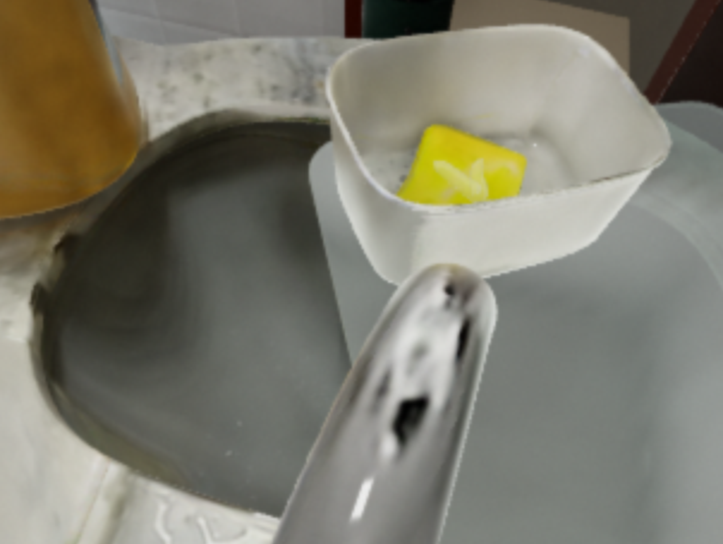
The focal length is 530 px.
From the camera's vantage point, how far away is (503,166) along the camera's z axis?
361 mm

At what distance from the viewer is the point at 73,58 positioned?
0.304 metres

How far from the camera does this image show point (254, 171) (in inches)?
19.03

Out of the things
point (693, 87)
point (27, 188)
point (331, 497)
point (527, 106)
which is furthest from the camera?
point (693, 87)

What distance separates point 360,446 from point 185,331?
1.390ft

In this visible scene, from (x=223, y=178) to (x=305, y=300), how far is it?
12.8cm

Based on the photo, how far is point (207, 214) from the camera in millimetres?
476

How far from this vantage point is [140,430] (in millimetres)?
383

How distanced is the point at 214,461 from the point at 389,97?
290mm

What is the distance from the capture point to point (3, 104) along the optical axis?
292 mm

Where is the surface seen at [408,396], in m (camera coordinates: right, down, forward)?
(0.006, 0.016, 0.064)

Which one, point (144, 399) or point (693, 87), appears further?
point (693, 87)

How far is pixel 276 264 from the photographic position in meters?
0.511

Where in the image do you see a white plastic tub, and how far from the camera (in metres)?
[568, 168], 0.387 metres

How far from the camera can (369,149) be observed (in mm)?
383

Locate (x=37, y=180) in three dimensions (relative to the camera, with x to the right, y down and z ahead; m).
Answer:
(-0.185, -0.047, 0.328)

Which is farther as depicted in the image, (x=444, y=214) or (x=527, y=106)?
(x=527, y=106)

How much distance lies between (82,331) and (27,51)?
182 millimetres
